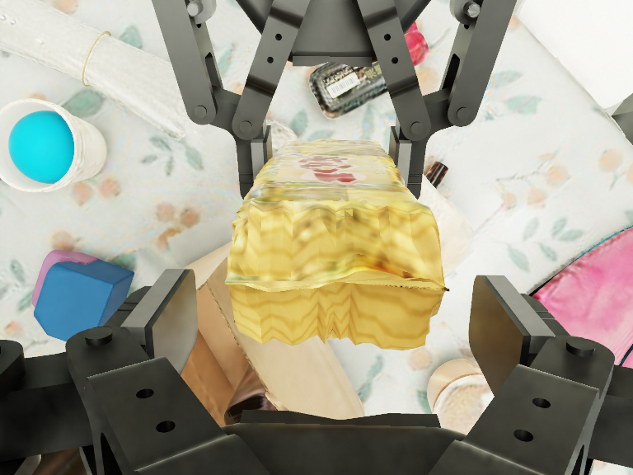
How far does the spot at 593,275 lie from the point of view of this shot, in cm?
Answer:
Approx. 50.2 cm.
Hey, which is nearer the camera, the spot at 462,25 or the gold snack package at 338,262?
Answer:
The gold snack package at 338,262.
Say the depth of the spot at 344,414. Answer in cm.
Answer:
Approx. 42.3 cm.
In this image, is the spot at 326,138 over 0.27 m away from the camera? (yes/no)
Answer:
Yes.
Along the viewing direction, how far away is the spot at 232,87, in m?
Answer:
Approx. 0.511 m.
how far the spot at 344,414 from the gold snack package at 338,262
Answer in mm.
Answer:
Approx. 309 mm.
